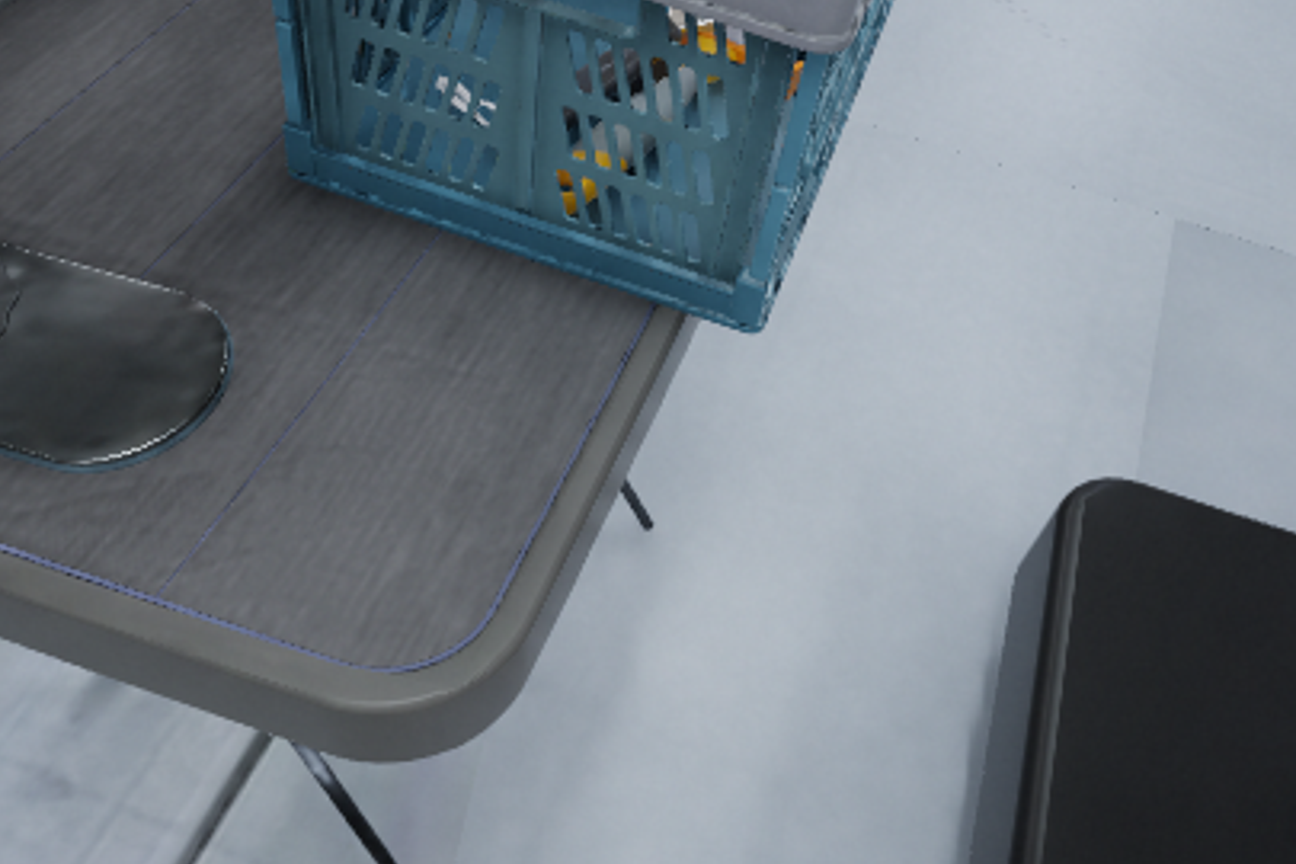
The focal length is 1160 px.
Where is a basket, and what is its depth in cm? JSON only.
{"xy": [369, 110], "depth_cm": 47.6}
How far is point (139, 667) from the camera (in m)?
0.342
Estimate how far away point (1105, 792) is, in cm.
89.5
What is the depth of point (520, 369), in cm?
40.5
